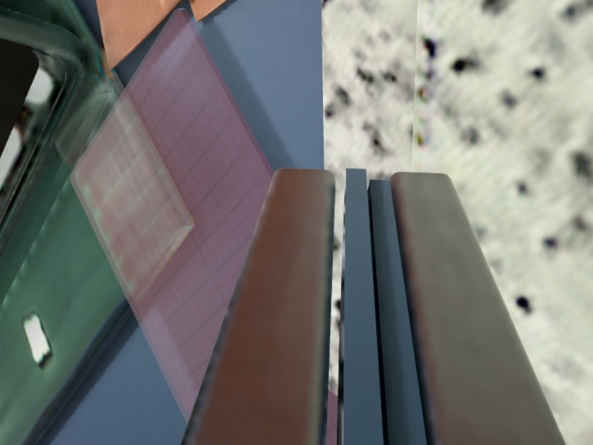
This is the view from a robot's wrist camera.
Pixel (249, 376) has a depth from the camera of 2 inches.
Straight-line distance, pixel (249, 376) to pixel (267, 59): 9 inches.
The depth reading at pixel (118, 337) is 14 inches.
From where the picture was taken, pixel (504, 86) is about 4 inches away.
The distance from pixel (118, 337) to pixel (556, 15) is 12 inches.
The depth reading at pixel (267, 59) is 11 inches.
